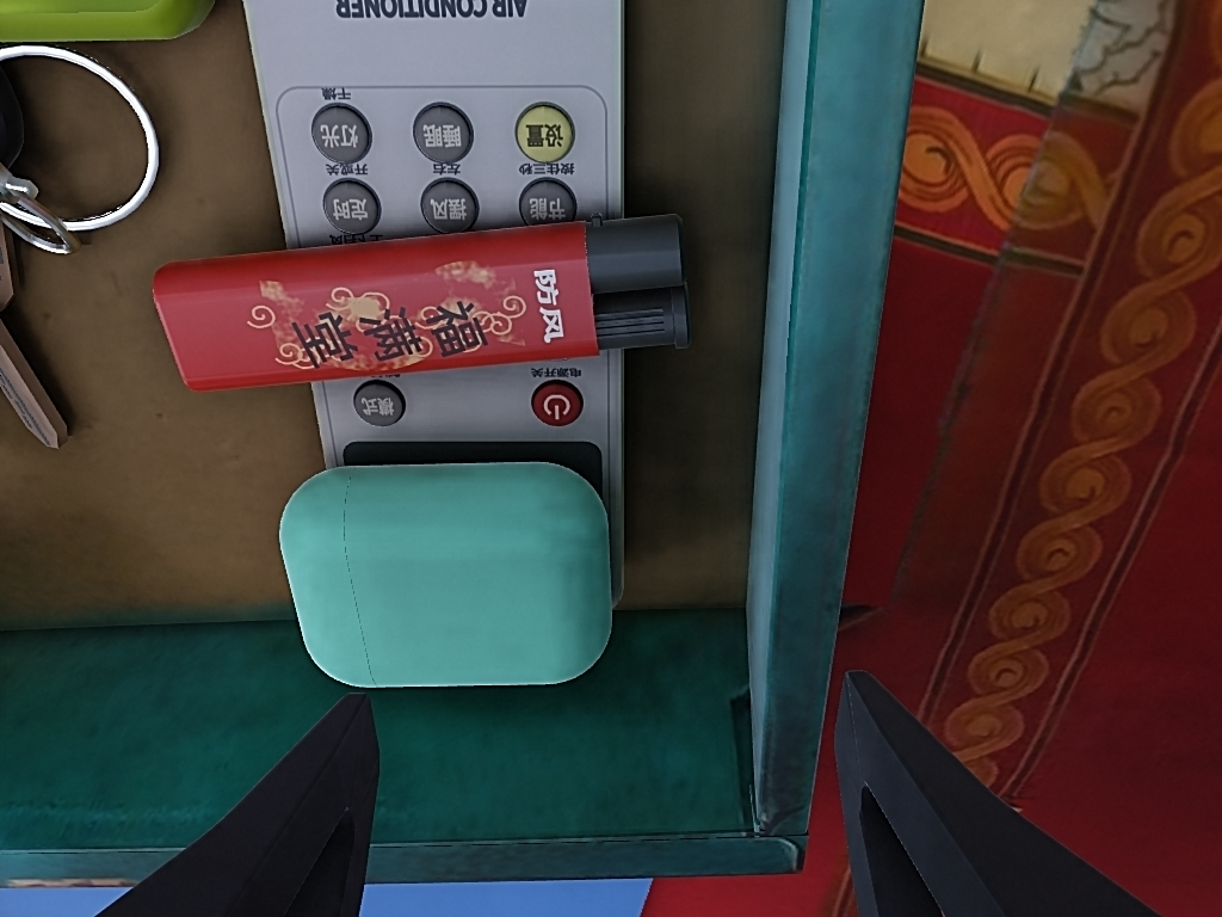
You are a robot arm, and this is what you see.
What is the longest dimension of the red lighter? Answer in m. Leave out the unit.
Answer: 0.080
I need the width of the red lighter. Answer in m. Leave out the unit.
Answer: 0.021
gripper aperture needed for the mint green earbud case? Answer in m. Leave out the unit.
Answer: 0.054
